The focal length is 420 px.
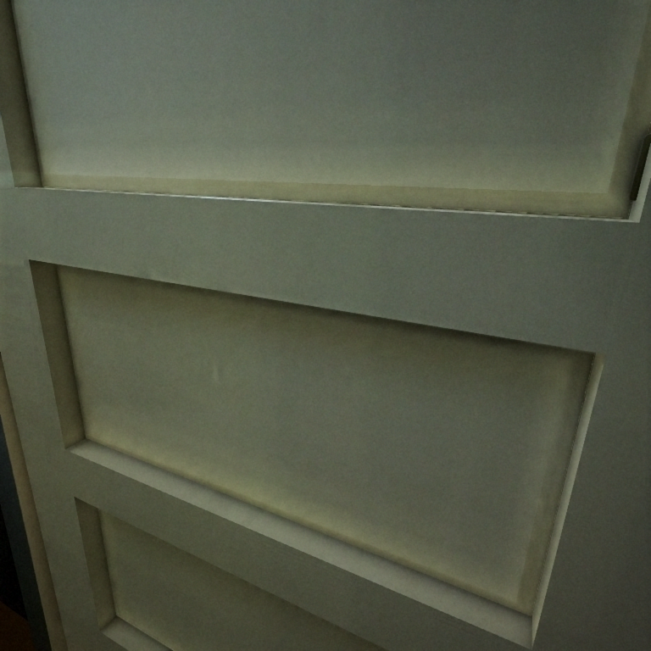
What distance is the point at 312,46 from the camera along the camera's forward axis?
0.344m

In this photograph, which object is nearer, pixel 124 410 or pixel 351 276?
pixel 351 276

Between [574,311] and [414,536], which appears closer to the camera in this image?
[574,311]

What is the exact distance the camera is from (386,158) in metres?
0.342

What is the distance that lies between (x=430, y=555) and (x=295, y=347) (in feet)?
0.826

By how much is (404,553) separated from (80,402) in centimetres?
50.5

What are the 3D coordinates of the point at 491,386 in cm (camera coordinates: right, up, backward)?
(13.9, -5.2, -35.6)

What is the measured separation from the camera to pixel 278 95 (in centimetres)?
36.7

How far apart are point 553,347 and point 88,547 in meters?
0.757

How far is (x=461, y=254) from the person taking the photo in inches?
12.25

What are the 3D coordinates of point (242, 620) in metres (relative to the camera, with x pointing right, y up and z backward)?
(-0.118, -0.417, -0.599)

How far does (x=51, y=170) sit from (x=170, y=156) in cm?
19.6

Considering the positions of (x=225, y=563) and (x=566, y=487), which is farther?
(x=225, y=563)

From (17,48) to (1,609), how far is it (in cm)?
110.1

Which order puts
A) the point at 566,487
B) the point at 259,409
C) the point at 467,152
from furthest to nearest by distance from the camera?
the point at 259,409 > the point at 566,487 > the point at 467,152

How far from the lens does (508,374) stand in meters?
0.347

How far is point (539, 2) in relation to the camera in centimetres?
27.4

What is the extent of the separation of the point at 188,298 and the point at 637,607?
0.489 m

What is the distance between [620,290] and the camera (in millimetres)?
275

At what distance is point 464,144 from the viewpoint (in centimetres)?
31.5

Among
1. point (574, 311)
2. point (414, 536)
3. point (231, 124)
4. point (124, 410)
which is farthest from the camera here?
point (124, 410)

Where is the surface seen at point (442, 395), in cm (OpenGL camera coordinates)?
(10.4, -6.2, -37.7)

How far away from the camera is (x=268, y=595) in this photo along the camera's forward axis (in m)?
0.559
